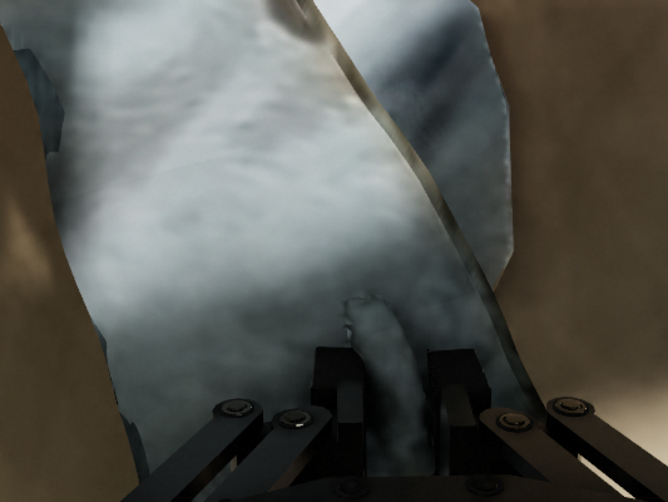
How much further from the lens than the spot at pixel (102, 101) is the spot at pixel (532, 131), in meters? Use a full sentence.
=> The extra depth of the spot at pixel (532, 131) over the spot at pixel (102, 101) is 0.095 m.
ok so the spot at pixel (421, 200) and the spot at pixel (642, 57), which one is further away from the camera in this shot
Use a full sentence.
=> Seen from the camera, of the spot at pixel (421, 200) and the spot at pixel (642, 57) the further one is the spot at pixel (642, 57).
From this vantage point, how far off is the spot at pixel (618, 139), in meters? Use a full sentence.
=> Seen from the camera, the spot at pixel (618, 139) lies at a depth of 0.265 m.
For this image, determine the depth of the spot at pixel (246, 196). Answer in meters. Use a full sentence.
=> Relative to the camera, the spot at pixel (246, 196) sits at a depth of 0.166 m.
Depth reading at the spot at pixel (57, 195), in meters? Use a full sentence.
=> The distance from the camera to the spot at pixel (57, 195) is 0.166 m.
